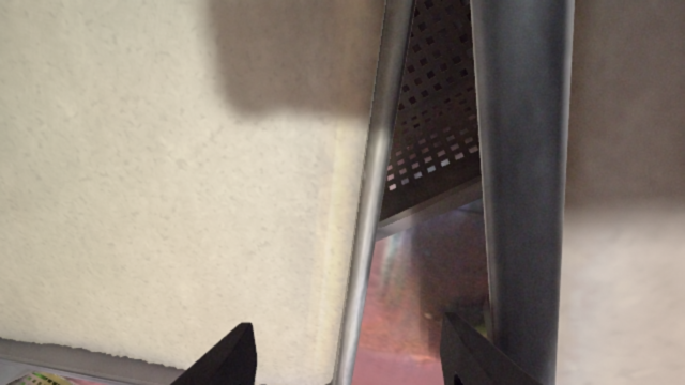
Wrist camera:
Q: Give me the range from the camera to the point at (361, 29). I need it in cm.
A: 21.4
Q: how much deeper in the frame is the point at (468, 209) than the point at (421, 167)
I need it in cm.
A: 10.8
Q: i need the depth for the brown mesh basket @ (428, 191)
I need it in cm.
A: 32.2
Q: Which is farther away in this picture, the point at (533, 247) or the point at (393, 323)?
A: point at (393, 323)
Q: Ranking the point at (146, 334) and the point at (461, 257) by distance from the camera, which comes out farther?
A: point at (461, 257)
